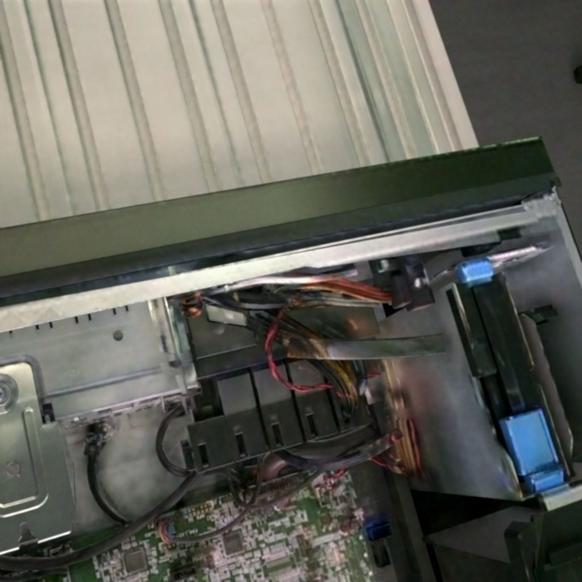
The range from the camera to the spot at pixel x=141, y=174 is 489 millimeters.
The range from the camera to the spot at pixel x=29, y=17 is 500 millimeters.
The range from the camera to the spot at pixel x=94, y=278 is 290 millimeters.
